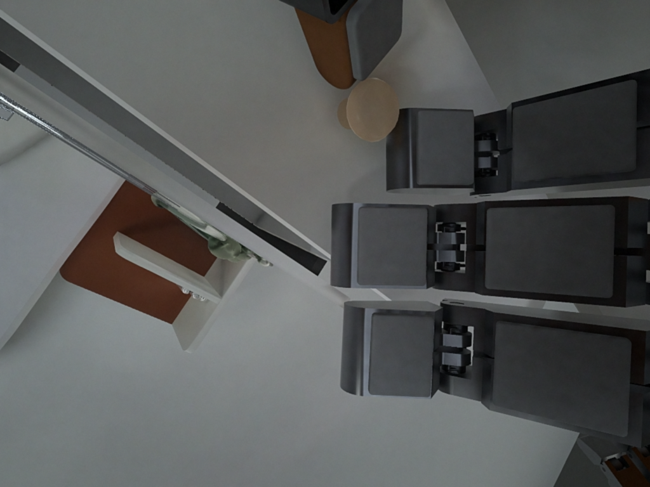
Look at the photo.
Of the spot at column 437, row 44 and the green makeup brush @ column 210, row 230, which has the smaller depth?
That's the spot at column 437, row 44.
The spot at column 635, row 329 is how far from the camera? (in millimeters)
94 mm.
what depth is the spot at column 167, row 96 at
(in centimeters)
Looks like 9.8 cm.
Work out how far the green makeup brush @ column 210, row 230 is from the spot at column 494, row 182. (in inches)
The distance is about 12.2 in.
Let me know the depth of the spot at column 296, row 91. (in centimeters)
Roughly 11.8 cm from the viewpoint.
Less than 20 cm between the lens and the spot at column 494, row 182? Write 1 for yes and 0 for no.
1
